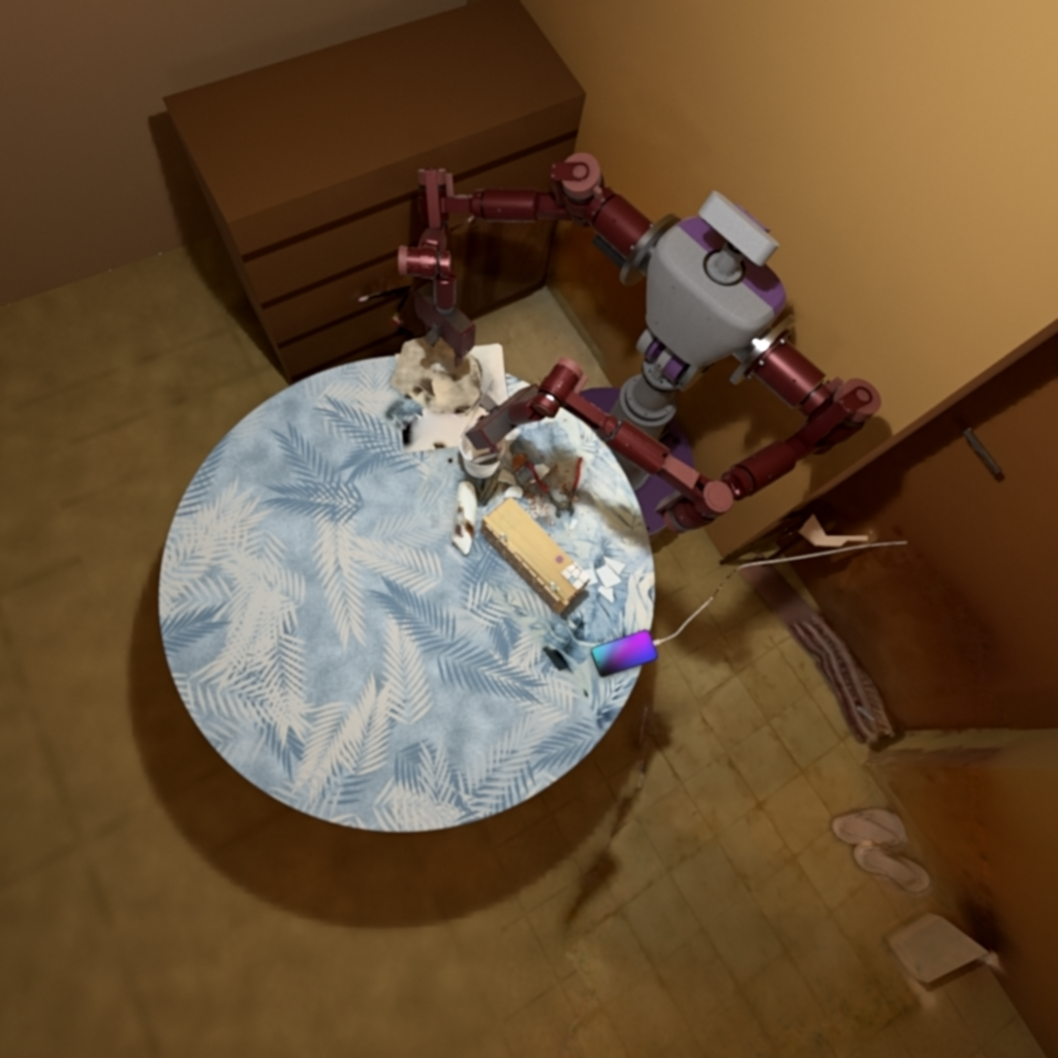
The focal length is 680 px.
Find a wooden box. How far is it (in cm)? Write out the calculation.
Pixel: (552, 576)
Edges: (490, 512), (574, 597)
Span in the image = sqrt((574 - 490)^2 + (597 - 512)^2) = 120 px
Physical span: about 27.9 cm
Depth = focal length * physical span / span in the image = 680 * 27.9 / 120 = 158.1 cm
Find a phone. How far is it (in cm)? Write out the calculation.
Pixel: (602, 655)
Edges: (594, 663), (653, 643)
Span in the image = sqrt((653 - 594)^2 + (663 - 643)^2) = 62 px
Physical span: about 15.6 cm
Depth = focal length * physical span / span in the image = 680 * 15.6 / 62 = 171.1 cm
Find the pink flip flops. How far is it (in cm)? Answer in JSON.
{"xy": [880, 826], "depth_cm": 230.1}
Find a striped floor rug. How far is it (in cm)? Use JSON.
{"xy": [866, 706], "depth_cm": 241.8}
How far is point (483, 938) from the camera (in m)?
2.072
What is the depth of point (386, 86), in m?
1.936
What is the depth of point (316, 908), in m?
2.046
